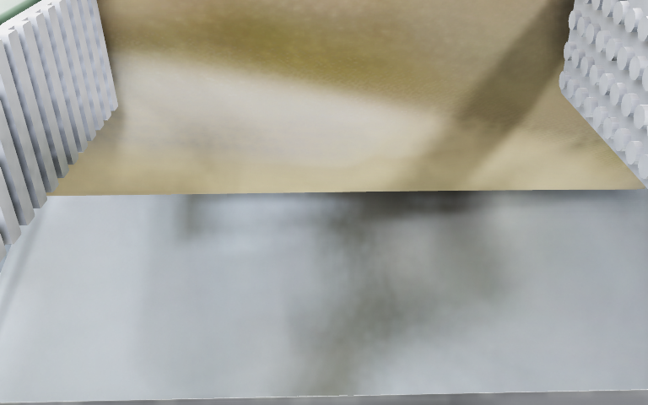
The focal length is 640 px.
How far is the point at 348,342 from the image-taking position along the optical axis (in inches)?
7.23

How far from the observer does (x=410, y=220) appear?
0.641 ft

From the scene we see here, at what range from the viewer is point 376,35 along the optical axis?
11.6 centimetres

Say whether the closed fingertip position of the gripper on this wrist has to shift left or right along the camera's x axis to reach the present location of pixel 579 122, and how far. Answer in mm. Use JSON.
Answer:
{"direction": "right", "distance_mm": 55}

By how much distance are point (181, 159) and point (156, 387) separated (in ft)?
0.29

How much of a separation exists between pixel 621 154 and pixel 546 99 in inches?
1.82

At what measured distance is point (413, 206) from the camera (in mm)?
197

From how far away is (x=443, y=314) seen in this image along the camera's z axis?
0.18 m

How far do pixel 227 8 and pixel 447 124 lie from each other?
5.6cm

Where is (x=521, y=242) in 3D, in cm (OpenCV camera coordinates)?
(5.6, 1.1, 18.0)

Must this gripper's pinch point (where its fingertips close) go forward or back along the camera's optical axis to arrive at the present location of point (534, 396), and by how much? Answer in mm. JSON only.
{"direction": "back", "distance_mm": 93}

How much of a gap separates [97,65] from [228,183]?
0.06m

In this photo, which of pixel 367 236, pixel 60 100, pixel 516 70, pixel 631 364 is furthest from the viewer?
pixel 367 236

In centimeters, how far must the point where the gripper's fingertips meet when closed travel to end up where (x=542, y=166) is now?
6.9

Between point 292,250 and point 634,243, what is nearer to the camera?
point 634,243

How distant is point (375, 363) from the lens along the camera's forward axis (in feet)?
0.58

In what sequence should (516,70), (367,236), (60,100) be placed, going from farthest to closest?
1. (367,236)
2. (516,70)
3. (60,100)

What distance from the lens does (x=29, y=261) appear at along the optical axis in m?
0.24

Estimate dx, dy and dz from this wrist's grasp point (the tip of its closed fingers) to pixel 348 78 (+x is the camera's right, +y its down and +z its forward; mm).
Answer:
(3, 9, 8)

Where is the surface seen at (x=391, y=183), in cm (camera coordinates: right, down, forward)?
(1.7, -0.5, 16.1)

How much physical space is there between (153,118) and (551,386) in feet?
0.38

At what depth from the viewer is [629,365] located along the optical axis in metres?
0.15

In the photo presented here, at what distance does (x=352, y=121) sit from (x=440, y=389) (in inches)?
3.06

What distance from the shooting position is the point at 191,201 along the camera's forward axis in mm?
230

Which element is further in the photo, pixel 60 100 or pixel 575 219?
pixel 575 219

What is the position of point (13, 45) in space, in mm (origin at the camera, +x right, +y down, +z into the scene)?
(-38, -19, 77)

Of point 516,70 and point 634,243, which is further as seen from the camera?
point 634,243
